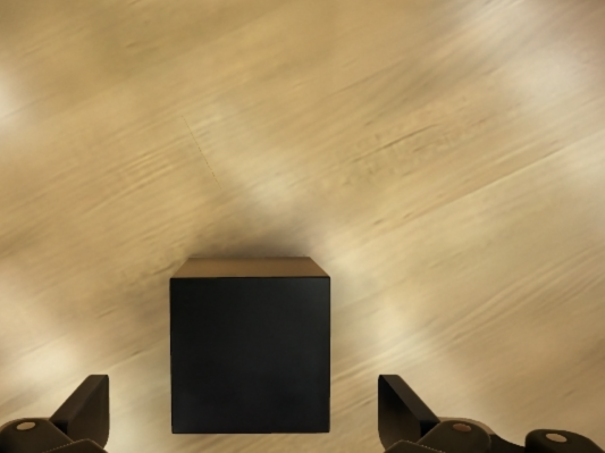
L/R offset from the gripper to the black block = 0.4 in to the right
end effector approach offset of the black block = 1.3 in
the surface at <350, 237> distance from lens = 10.9 in
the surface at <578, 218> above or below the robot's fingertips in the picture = Above
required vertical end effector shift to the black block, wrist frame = 0.3 in up
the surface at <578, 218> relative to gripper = 7.1 in to the right, then 2.2 in up, then 4.0 in forward
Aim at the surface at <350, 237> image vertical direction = Up
